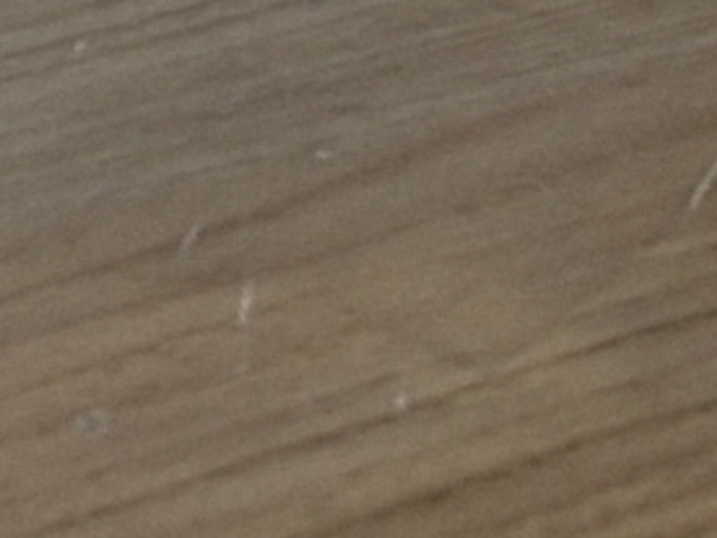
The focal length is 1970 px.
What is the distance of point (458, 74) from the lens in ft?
0.972

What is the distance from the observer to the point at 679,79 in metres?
0.292

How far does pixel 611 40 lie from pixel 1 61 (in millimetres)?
93

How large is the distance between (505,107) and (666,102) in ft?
0.078

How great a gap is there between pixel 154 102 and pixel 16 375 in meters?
0.052

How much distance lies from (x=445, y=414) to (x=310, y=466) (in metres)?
0.019

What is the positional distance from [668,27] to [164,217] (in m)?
0.082

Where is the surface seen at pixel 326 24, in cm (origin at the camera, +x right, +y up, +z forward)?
(-0.5, 3.8, 30.5)

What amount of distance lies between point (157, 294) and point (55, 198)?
0.024 meters

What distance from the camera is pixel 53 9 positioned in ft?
1.023

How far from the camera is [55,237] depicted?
0.922 ft

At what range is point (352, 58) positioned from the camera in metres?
0.300

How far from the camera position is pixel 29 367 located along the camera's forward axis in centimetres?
26.6

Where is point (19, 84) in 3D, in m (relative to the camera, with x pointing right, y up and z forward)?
(-0.051, 0.028, 0.302)

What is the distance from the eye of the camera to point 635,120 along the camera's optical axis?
11.31 inches

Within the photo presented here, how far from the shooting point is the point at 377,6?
1.008ft

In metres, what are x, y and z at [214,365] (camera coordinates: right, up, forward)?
(-0.019, -0.013, 0.264)

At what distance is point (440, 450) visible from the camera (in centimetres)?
25.2
